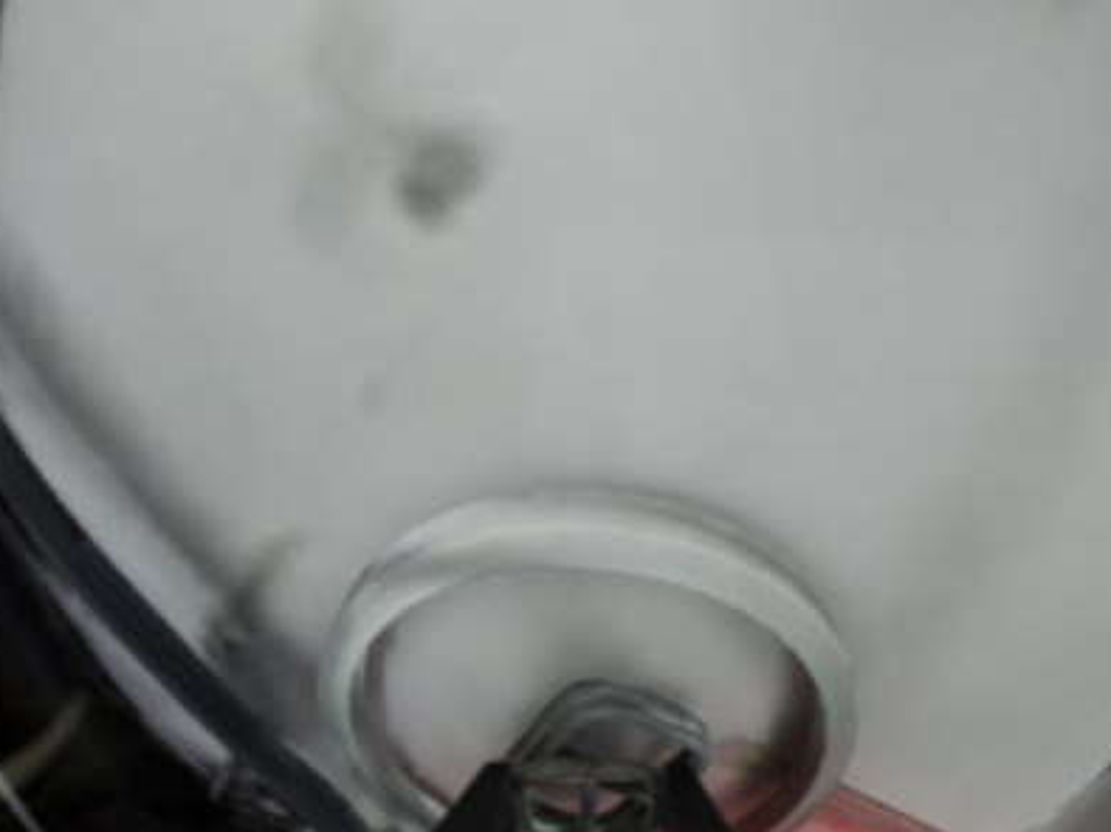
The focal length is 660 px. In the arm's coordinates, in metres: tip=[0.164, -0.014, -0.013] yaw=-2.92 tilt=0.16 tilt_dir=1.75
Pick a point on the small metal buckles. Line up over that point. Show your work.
Small metal buckles: pixel (602, 689)
Spot straight below the gripper: (591, 727)
Error right in the picture ≈ 0.002 m
Error up in the picture ≈ 0.014 m
Picture right, in the arm's axes = (cos(yaw), sin(yaw)) = (cos(-2.92), sin(-2.92)) = (-0.976, -0.220)
Picture up, in the arm's axes = (-sin(yaw), cos(yaw)) = (0.220, -0.976)
Move = error right × picture right + error up × picture up = 0.002 × (-0.976, -0.220) + 0.014 × (0.220, -0.976) = (0.001, -0.014) m
Target = tip + move = (0.164, -0.014) + (0.001, -0.014) = (0.165, -0.028) m
Length of the move = √(0.001² + (-0.014)²) = 0.014 m
Already lined up (within 0.02 m)? 0.014 < 0.02, so yes
